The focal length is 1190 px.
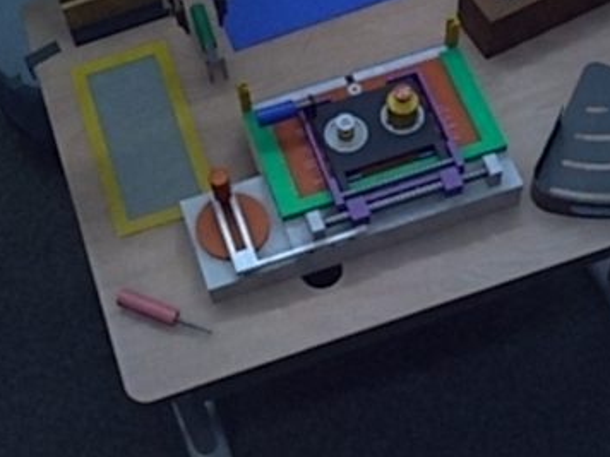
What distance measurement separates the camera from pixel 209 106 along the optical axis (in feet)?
4.819

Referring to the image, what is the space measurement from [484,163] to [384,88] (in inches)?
5.82

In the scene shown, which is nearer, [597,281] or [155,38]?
[155,38]

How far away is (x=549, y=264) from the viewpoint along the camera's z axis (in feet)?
4.408

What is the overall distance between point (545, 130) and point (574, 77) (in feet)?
0.283

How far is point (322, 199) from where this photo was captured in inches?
52.11

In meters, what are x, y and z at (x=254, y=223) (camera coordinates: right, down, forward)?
(-0.057, -0.006, 1.331)

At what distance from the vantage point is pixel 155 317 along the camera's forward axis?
132.3 centimetres

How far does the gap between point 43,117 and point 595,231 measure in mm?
984

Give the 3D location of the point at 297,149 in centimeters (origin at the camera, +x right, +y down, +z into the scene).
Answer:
(-0.9, -9.0, 136.3)

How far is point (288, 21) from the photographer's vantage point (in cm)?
151.9

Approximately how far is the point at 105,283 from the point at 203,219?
5.44 inches

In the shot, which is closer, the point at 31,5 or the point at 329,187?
the point at 329,187

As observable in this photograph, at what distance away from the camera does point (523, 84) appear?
1.458m

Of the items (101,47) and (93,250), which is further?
(101,47)

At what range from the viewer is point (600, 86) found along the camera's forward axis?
1.448 meters

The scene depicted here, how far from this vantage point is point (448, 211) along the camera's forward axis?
1332 millimetres
